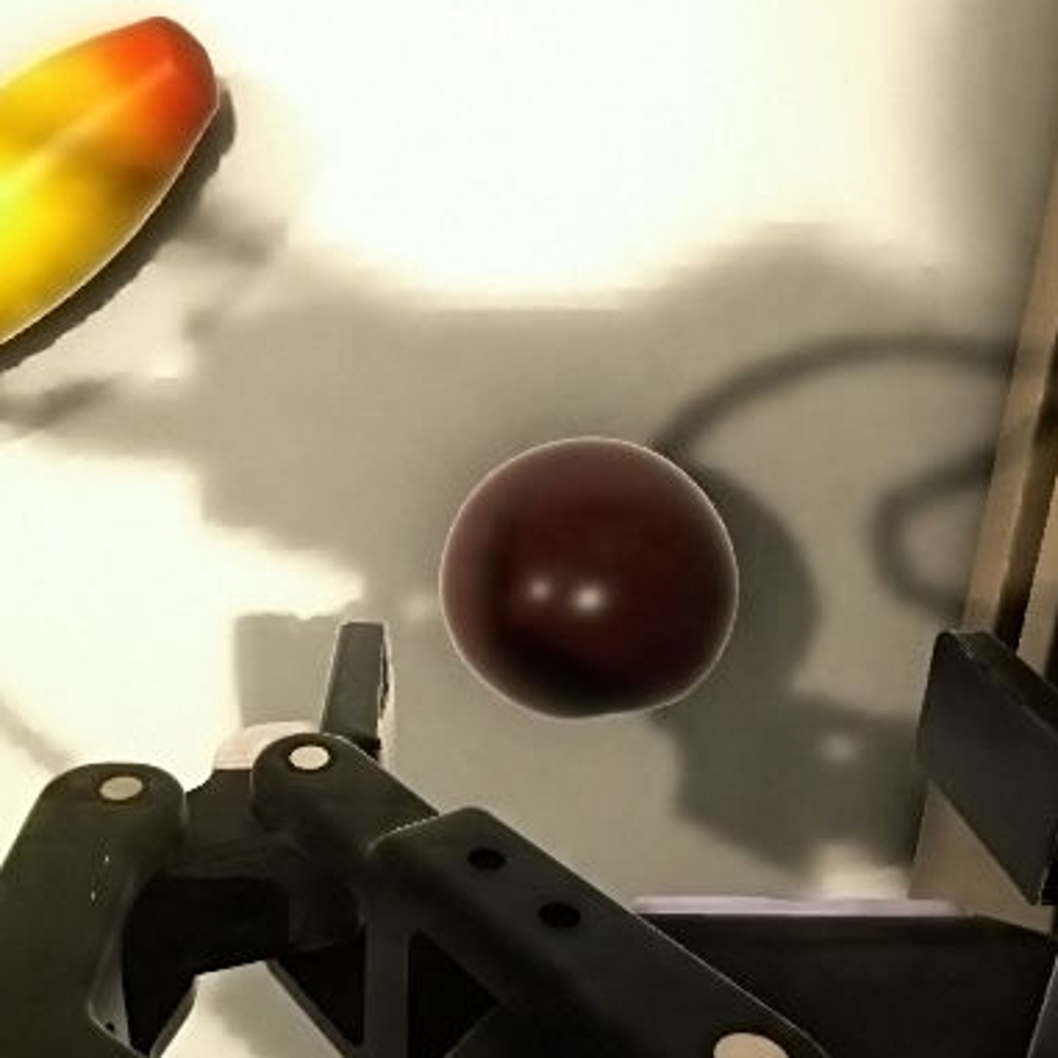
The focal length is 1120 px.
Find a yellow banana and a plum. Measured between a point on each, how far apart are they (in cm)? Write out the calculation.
Yellow banana: pixel (1, 251), depth ≈ 18.1 cm
Plum: pixel (556, 540), depth ≈ 18.8 cm
Offset in the image plane ≈ 10.2 cm
Depth offset = 18.8 - 18.1 = 0.7 cm
Total distance = sqrt(offset in the image plane^2 + depth offset^2) = sqrt(10.2^2 + 0.7^2) = 10.2 cm
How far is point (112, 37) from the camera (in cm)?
17.7
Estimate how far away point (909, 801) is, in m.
0.258
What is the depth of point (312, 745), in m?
0.118
